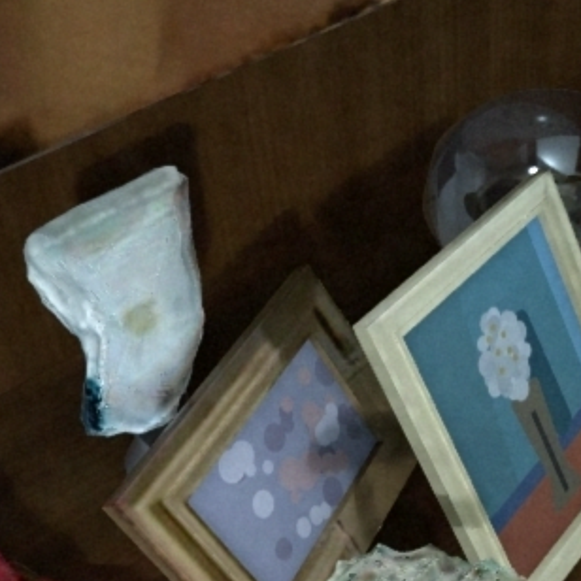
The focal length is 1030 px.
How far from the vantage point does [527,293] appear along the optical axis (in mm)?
540

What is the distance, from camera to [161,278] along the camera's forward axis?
20.38 inches

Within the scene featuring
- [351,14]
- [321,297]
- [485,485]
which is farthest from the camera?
[321,297]

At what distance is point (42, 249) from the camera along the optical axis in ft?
1.584

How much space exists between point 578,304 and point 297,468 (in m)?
0.181

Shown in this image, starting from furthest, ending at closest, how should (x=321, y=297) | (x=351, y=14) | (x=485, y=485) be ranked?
(x=321, y=297) → (x=485, y=485) → (x=351, y=14)

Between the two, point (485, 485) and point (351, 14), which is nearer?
point (351, 14)

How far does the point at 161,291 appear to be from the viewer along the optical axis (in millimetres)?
519

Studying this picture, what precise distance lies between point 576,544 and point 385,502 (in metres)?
0.113

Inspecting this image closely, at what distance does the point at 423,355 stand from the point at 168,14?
23.7cm

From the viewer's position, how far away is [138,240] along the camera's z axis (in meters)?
0.503

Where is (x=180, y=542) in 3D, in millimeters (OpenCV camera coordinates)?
(-53, 122, 502)

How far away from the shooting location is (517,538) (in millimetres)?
538

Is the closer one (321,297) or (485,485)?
(485,485)

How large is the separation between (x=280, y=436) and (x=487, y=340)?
0.128m

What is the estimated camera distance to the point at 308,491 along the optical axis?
1.878ft

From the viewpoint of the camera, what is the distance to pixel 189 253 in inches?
20.91

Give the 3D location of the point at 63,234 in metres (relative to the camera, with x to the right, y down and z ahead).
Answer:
(-0.103, -0.025, 0.482)

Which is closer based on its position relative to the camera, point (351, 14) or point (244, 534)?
point (351, 14)

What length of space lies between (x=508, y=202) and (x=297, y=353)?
0.482ft

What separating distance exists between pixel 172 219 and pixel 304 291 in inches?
4.38

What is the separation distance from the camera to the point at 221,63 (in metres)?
0.328

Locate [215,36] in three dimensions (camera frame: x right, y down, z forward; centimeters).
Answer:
(-2.2, -7.8, 32.2)
